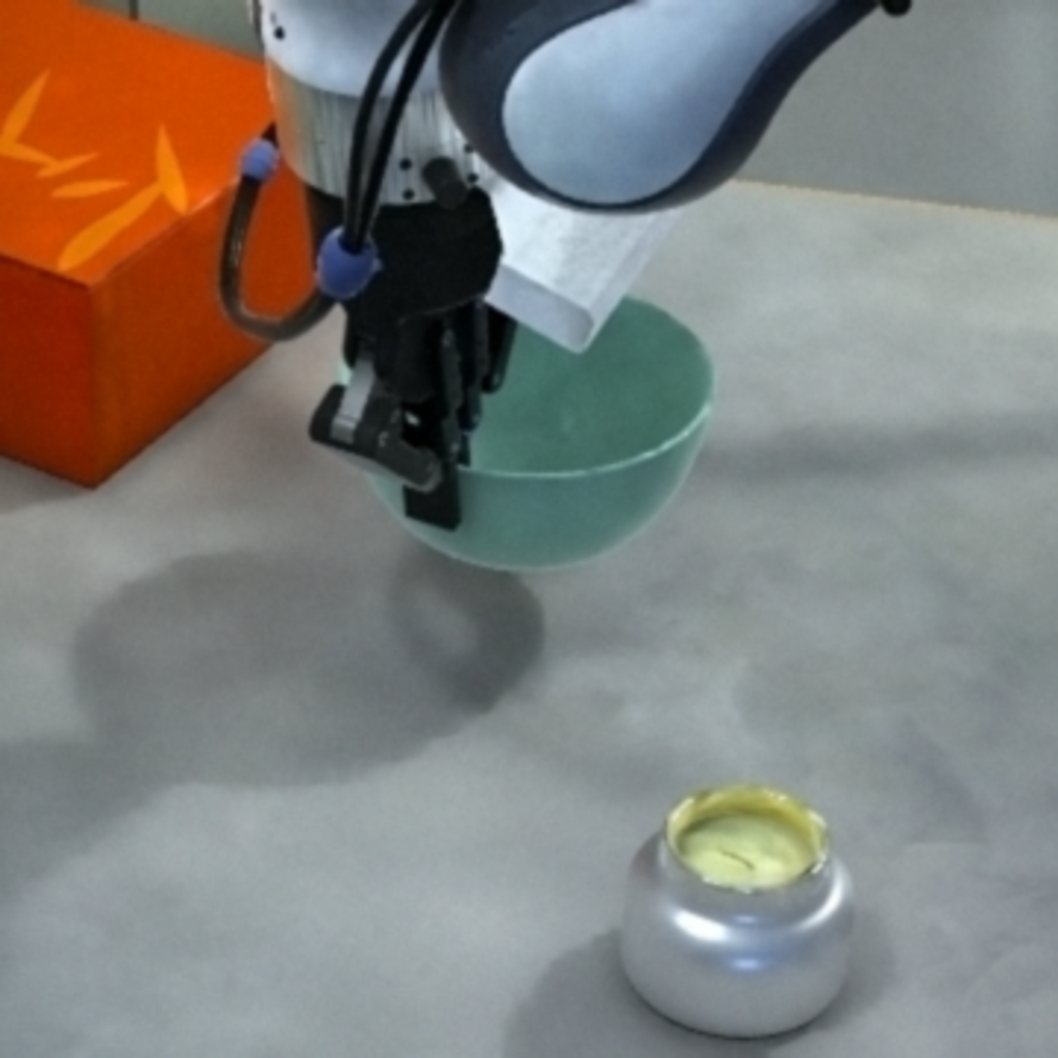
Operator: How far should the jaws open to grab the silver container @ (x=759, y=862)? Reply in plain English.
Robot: Somewhere near 79 mm.
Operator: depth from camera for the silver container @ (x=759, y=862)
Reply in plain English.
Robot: The silver container @ (x=759, y=862) sits about 1192 mm away.
